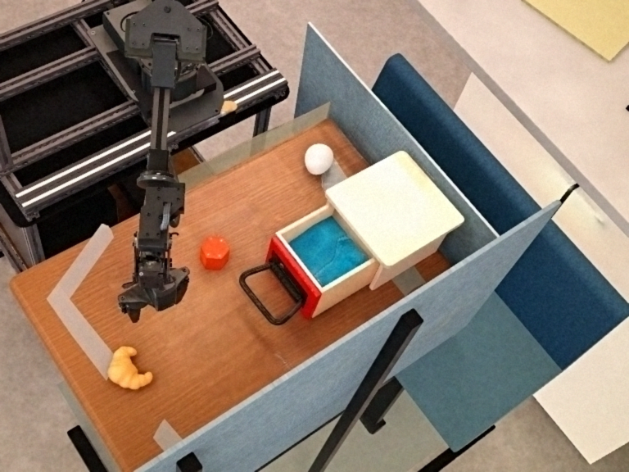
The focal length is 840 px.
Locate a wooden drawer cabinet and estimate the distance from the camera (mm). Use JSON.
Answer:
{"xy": [414, 230], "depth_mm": 1253}

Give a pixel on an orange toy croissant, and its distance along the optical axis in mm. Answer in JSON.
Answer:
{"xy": [127, 378], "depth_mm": 1164}

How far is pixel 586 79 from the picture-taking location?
61.23 inches

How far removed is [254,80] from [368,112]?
0.764 ft

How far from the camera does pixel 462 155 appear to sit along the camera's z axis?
4.988ft

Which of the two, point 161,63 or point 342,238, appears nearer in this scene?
point 161,63

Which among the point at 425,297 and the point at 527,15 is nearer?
the point at 425,297

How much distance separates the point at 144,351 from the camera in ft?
3.956

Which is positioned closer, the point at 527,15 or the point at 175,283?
the point at 175,283

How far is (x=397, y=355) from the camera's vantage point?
1.095m

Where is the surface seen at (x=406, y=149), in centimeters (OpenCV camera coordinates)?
(14.7, -13.8, 133.8)

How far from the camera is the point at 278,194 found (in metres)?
1.372

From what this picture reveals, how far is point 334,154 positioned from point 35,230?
0.518m

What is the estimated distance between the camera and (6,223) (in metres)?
1.752

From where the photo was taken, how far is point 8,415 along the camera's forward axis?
5.904 ft

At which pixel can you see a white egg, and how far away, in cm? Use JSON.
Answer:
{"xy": [322, 152], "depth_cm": 137.5}

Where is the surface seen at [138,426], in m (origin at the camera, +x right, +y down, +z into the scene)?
(-0.241, 0.261, 1.152)

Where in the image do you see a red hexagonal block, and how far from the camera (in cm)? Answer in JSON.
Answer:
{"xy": [214, 247], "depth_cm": 126.1}

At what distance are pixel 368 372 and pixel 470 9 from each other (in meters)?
0.782

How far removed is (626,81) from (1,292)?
4.650 ft

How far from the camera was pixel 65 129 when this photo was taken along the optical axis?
1.418 m
